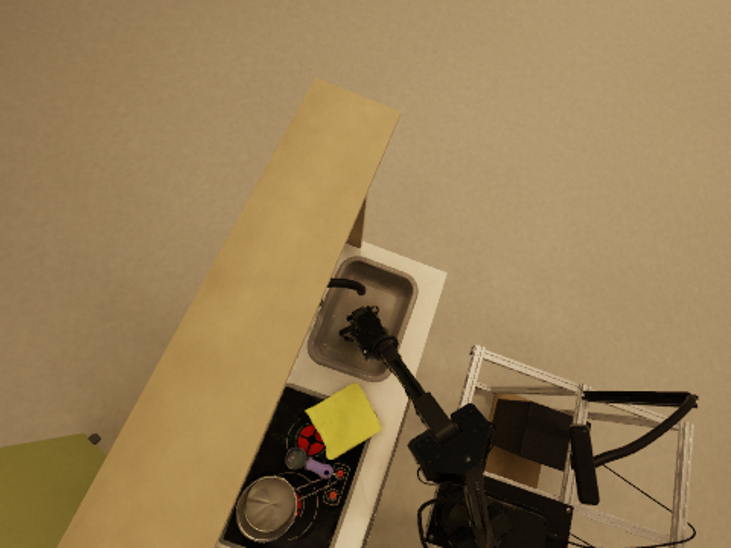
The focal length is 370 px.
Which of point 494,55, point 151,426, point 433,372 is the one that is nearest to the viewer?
point 151,426

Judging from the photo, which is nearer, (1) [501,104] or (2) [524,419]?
(2) [524,419]

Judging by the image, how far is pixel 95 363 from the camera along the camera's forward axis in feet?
4.601

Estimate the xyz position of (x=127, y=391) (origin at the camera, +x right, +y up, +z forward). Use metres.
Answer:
(-0.795, -0.400, 1.379)

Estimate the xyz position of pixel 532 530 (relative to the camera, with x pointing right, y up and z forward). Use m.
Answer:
(0.306, -0.468, 0.651)

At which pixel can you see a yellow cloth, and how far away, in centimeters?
[338,426], 72.5 centimeters

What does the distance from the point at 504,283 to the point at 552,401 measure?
0.506 metres

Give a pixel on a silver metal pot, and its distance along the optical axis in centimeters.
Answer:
[273, 512], 68.6 centimeters

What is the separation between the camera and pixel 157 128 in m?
1.677

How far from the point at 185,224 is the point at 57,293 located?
47.2cm

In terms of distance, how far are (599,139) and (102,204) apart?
225.4 cm

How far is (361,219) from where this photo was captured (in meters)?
0.699

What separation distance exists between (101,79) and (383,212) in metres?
1.311

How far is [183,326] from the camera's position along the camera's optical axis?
0.353 m

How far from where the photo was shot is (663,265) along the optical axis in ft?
5.295

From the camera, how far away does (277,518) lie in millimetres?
684

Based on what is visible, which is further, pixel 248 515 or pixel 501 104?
pixel 501 104

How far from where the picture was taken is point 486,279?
155.4 centimetres

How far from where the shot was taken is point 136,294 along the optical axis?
147.5cm
